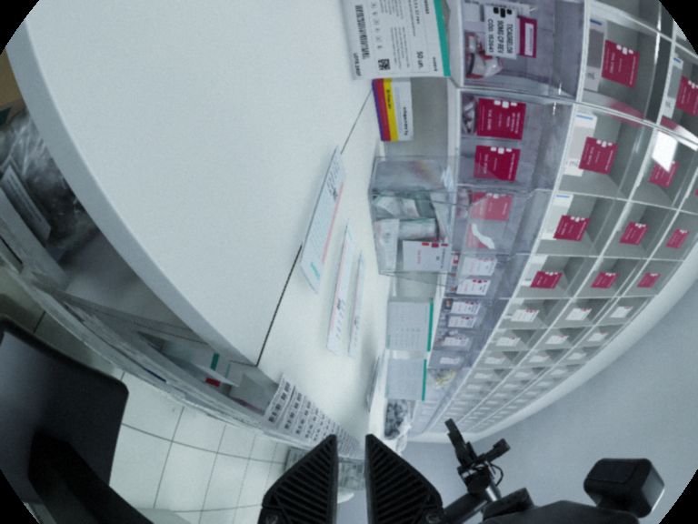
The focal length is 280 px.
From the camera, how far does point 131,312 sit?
0.470 ft

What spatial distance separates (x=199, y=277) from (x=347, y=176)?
23.1 centimetres

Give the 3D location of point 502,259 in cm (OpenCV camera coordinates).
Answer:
(38.2, -0.6, 62.6)

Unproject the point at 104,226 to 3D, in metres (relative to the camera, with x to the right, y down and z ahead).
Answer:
(-0.073, -0.011, 0.061)

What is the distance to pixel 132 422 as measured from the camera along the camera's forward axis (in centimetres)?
86.9

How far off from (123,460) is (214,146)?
5.005ft

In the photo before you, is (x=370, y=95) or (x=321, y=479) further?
(x=370, y=95)

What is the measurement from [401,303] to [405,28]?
0.616m

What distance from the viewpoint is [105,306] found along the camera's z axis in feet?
0.500

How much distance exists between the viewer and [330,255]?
240 millimetres

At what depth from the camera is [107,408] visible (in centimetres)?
61.2

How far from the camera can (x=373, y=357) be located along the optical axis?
1.733 feet

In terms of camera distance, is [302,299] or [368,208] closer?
[302,299]

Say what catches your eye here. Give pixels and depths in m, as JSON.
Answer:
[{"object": "clear plastic bin", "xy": [407, 198], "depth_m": 0.385}, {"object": "flat rectangular medical packet", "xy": [332, 328], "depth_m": 0.220}, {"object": "small colorful medicine box", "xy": [394, 113], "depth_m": 0.496}, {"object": "wall bin", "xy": [467, 361], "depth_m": 1.173}]

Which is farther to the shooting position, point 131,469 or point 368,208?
point 131,469

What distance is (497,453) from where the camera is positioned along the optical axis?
61.9 centimetres

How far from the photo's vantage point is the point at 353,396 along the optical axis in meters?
0.347

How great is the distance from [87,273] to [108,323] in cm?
7.5
